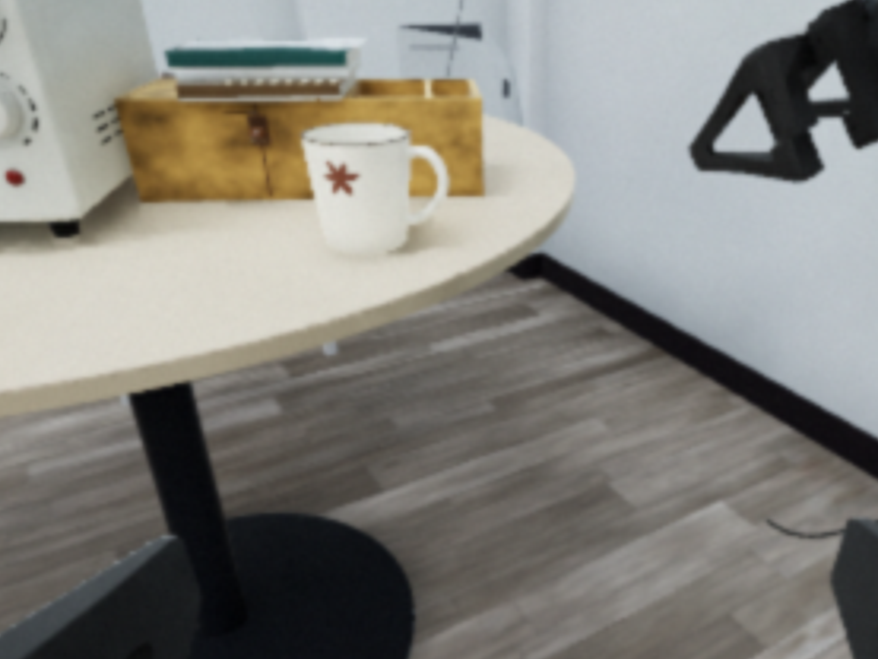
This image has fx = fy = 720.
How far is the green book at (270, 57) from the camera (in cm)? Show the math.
Real size ≈ 16.5 cm
Opposite edges: (164, 57), (360, 57)
Size in pixels = 360 - 164 = 196 px
Distance from the camera = focal length · real size / size in pixels = 720 · 16.5 / 196 = 60.6 cm
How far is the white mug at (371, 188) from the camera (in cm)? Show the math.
Real size ≈ 9.6 cm
Opposite edges: (314, 188), (446, 188)
Size in pixels = 446 - 314 = 132 px
Distance from the camera = focal length · real size / size in pixels = 720 · 9.6 / 132 = 52.4 cm
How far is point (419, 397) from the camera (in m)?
1.783
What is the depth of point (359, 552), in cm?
128.1
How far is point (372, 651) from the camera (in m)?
1.099
